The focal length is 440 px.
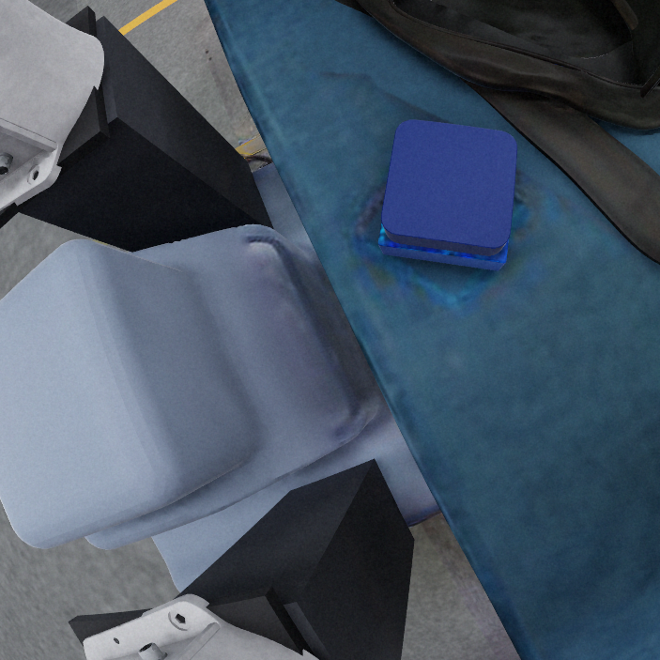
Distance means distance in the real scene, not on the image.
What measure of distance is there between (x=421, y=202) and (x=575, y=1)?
0.199 meters

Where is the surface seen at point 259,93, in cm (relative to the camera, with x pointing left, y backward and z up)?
(4.9, -25.7, 15.2)

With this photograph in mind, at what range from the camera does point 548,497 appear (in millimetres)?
210

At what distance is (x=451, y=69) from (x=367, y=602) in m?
0.406

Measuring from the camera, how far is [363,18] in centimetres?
24.4

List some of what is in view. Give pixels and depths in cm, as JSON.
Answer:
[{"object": "blue box", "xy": [436, 172], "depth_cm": 18.9}]

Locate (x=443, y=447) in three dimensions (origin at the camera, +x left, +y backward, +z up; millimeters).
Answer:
(-59, -224, -63)

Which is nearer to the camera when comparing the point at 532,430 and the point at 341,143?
the point at 532,430

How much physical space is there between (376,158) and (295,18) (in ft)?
0.433

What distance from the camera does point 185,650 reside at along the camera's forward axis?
0.673 feet

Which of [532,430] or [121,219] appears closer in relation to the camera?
[532,430]

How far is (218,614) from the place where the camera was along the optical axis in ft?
0.783

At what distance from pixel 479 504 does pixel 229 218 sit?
450 millimetres

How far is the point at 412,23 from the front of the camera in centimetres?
21.8

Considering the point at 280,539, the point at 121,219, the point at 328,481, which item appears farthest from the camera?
the point at 328,481

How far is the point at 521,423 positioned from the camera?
215 millimetres

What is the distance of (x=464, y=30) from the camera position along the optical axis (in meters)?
0.224

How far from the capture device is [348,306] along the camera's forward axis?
239 mm
